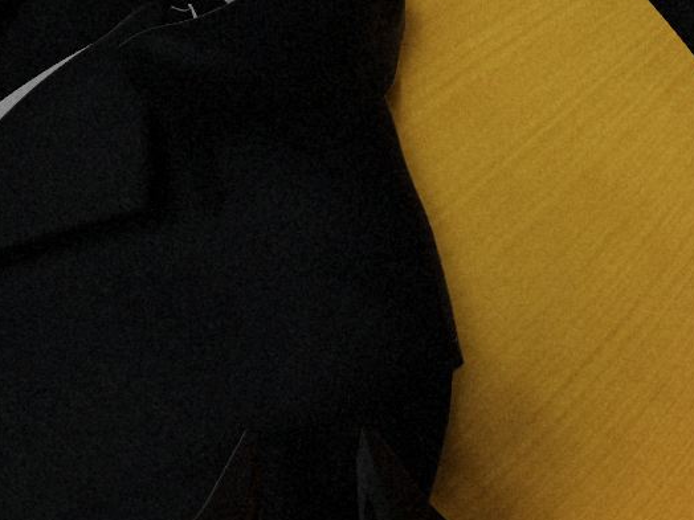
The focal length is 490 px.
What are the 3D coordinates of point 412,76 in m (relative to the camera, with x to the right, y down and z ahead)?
(0.027, -0.073, 0.184)

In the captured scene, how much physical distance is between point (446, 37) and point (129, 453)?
0.197 m

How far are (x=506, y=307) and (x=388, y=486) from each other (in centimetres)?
10.6

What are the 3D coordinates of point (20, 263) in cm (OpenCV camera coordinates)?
(-11.0, 0.0, 13.9)

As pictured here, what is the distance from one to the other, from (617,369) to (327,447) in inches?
4.88

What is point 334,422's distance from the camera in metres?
0.140

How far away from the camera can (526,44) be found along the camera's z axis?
19.5cm

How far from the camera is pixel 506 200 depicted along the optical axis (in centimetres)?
18.0

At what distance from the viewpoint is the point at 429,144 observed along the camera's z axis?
180 millimetres

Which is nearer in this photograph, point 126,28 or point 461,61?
point 126,28

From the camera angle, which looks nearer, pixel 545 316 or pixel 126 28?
pixel 126 28

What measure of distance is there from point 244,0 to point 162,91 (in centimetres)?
3.5

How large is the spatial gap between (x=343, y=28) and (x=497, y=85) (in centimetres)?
8.4

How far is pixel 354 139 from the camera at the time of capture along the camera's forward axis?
14.9 cm

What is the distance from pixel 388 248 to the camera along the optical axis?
0.150m

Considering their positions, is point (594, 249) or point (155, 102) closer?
point (155, 102)

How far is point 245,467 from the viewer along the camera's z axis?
0.088 meters

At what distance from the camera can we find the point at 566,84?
0.638 feet

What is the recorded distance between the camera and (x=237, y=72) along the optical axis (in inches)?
4.66

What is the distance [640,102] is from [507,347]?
140 millimetres

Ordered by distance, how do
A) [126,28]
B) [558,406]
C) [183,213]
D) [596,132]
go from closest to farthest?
[126,28] < [183,213] < [558,406] < [596,132]

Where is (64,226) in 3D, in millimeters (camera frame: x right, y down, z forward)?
(-85, -11, 131)

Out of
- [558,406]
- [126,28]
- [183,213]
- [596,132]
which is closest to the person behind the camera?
[126,28]
